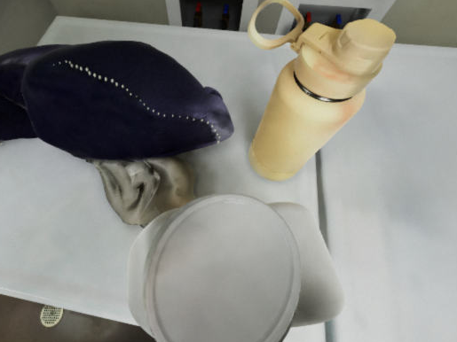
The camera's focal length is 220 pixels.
end effector to the yellow water bottle at 318,117 axial: 152 millimetres.
the grey cloth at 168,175 offset from the fingertips along pointing direction: 254 millimetres.
sideways and up-down gripper shift to the spot at 53,90: Left by 219 millimetres; up by 92 millimetres.
the grey cloth left or right of hand: Left.
